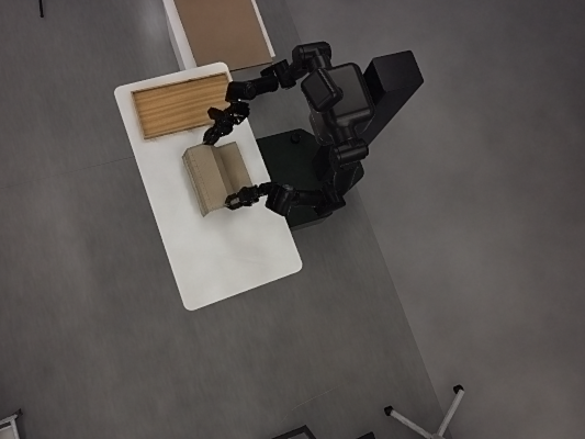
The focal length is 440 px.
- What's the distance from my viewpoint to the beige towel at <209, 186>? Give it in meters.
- The camera is 2.07 metres from the beige towel at <209, 186>.
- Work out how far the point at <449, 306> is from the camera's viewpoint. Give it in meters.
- Somewhere near 3.07 metres.
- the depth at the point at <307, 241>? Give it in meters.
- I'd say 3.01 metres.
